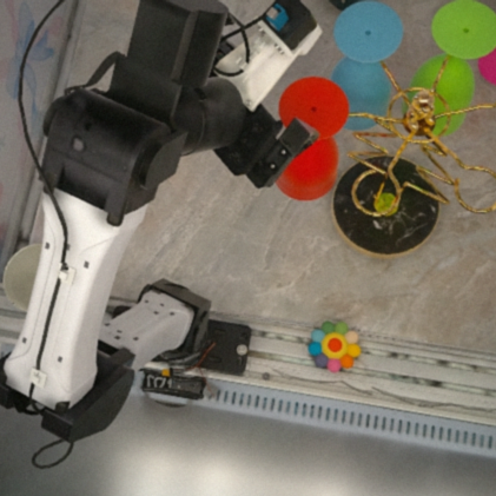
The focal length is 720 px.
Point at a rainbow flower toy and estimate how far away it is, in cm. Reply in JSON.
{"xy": [326, 341], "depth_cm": 99.5}
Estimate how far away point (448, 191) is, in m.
1.057
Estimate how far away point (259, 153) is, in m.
0.625
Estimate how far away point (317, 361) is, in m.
0.993
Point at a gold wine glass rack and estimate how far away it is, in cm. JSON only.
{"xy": [364, 202], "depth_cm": 103.8}
